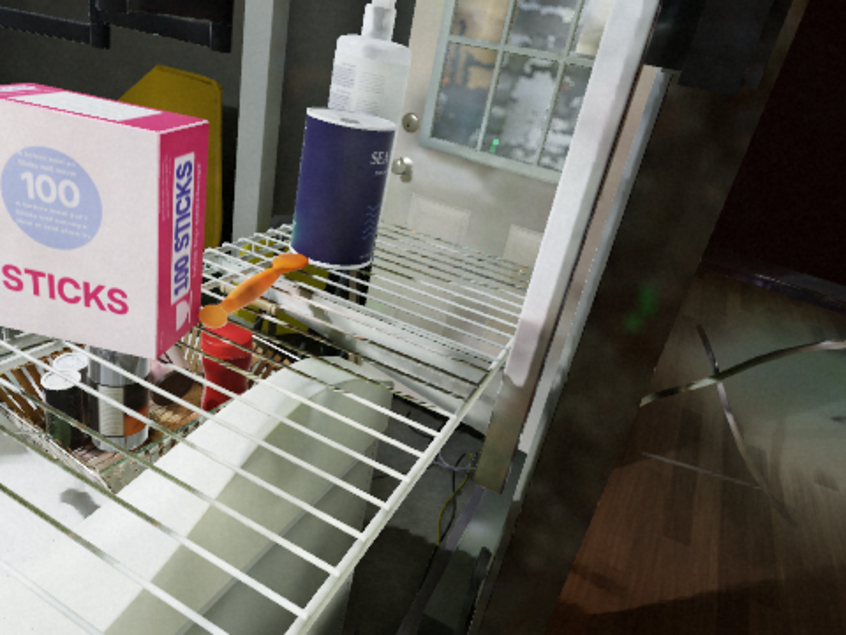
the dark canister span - 154 millimeters.
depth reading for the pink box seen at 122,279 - 364 millimeters.
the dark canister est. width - 82 millimeters.
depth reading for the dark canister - 544 millimeters.
